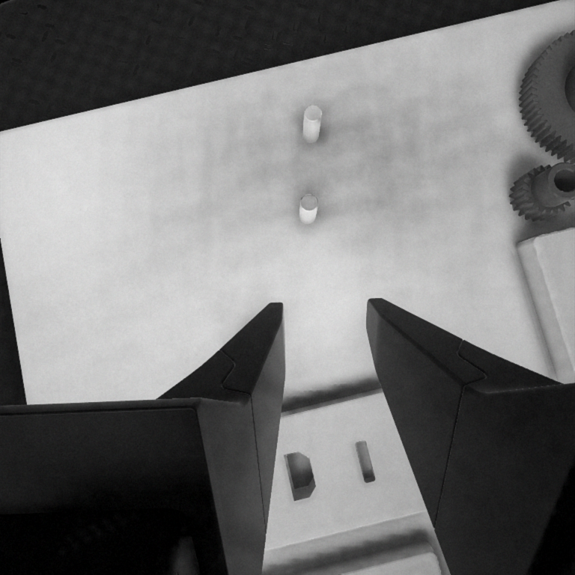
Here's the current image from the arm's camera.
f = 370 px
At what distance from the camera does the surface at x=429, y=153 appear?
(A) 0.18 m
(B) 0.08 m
A
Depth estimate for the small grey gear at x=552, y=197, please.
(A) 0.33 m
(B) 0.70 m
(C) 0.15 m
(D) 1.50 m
C
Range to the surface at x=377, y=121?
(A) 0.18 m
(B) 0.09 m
A
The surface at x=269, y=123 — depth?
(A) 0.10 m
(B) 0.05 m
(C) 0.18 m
C
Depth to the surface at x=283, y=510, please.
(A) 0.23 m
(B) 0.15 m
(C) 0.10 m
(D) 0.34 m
B
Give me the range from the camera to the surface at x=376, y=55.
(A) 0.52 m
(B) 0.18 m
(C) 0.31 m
B
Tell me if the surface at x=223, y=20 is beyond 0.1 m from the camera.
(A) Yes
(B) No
A
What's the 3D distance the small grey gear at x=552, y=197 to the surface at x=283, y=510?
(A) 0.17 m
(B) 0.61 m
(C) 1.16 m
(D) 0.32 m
A
